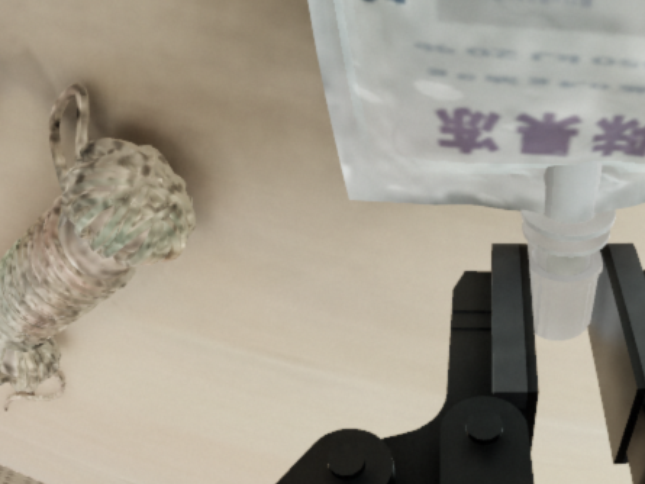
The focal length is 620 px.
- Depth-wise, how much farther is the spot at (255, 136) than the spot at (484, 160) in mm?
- 90 millimetres.
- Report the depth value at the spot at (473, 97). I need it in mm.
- 82 millimetres.
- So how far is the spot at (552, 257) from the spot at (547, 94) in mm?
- 36 millimetres.
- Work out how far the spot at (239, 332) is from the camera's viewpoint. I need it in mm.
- 251 millimetres.
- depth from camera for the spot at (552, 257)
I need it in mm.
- 103 millimetres.
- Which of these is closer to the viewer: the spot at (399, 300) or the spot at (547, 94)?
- The spot at (547, 94).
